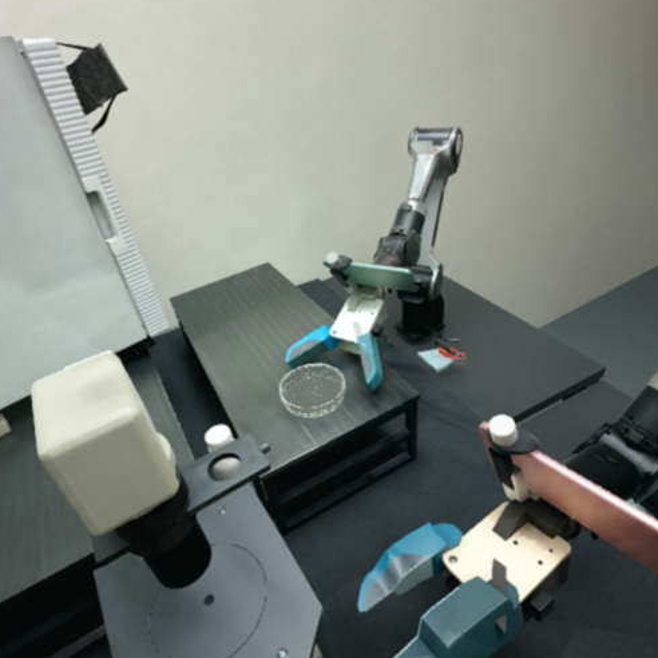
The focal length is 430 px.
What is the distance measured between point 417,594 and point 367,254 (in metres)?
1.036

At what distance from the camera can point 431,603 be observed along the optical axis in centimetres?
55.0

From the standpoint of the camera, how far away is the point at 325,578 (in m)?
0.591

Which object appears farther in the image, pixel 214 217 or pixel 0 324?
pixel 214 217

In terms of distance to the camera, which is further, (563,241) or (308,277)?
(563,241)

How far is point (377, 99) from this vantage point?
1.188 m

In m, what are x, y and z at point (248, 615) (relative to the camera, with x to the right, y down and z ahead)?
(-0.074, 0.262, 0.393)

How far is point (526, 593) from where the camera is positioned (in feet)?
1.102

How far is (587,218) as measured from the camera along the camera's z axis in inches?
77.04

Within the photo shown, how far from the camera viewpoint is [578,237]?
6.522ft

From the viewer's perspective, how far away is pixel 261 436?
61.8cm

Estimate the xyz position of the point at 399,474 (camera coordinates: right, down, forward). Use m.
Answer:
(0.116, 0.240, 0.715)

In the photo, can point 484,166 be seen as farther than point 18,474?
Yes

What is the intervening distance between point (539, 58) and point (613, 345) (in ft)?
4.267

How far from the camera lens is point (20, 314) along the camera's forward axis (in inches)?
24.44

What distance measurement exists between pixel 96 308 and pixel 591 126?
1.863 meters

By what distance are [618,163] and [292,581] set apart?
2181mm
